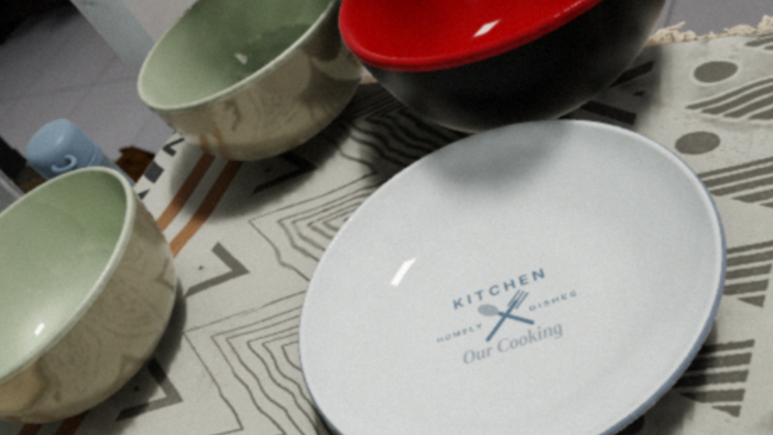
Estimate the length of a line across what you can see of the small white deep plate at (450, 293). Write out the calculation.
Physical size ~ 16.5 cm
Edge pixels: (311, 399), (712, 199)
Apparent size = sqrt((712 - 311)**2 + (399 - 199)**2) = 448 px
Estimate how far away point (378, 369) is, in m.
0.296
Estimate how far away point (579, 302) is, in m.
0.274
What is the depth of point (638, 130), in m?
0.319
